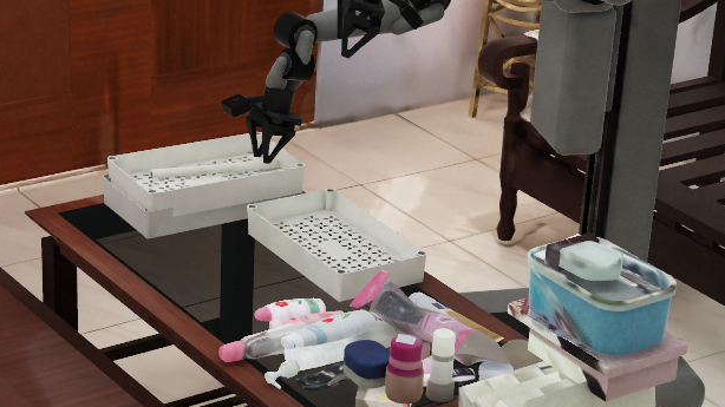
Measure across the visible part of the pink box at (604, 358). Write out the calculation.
Actual size ~ 23.7 cm
Edge pixels: (529, 340), (676, 376)
Apparent size = sqrt((676 - 529)**2 + (376 - 340)**2) = 151 px
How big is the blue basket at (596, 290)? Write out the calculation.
Actual size ~ 24.2 cm
Edge pixels: (528, 254), (664, 331)
Apparent size = sqrt((664 - 528)**2 + (331 - 254)**2) = 156 px
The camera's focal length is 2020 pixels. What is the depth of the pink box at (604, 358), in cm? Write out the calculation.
Depth = focal length * actual size / apparent size = 2020 * 23.7 / 151 = 317.0 cm
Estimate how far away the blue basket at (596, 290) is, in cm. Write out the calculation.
Depth = focal length * actual size / apparent size = 2020 * 24.2 / 156 = 313.4 cm
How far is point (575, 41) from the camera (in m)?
3.622
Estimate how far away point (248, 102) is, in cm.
371.1
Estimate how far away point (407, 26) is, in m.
3.830
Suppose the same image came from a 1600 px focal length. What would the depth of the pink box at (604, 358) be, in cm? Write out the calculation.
Depth = focal length * actual size / apparent size = 1600 * 23.7 / 151 = 251.1 cm
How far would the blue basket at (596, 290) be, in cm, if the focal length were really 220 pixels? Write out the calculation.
Depth = focal length * actual size / apparent size = 220 * 24.2 / 156 = 34.1 cm
